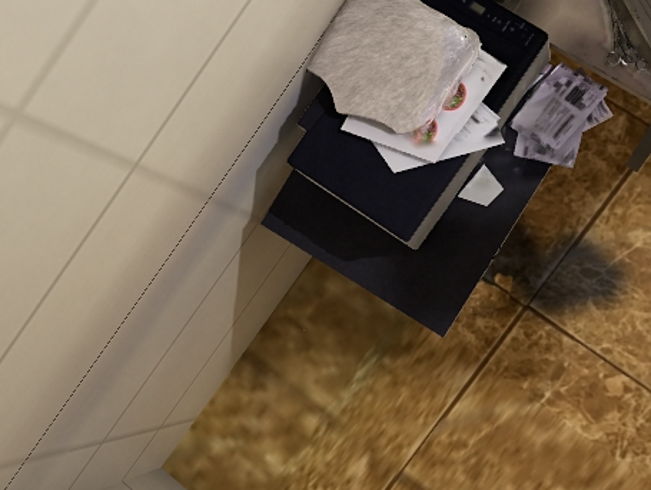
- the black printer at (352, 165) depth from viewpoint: 1.69 m
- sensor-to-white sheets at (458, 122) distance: 1.64 m
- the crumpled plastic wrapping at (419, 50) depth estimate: 1.57 m
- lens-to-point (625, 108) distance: 2.50 m
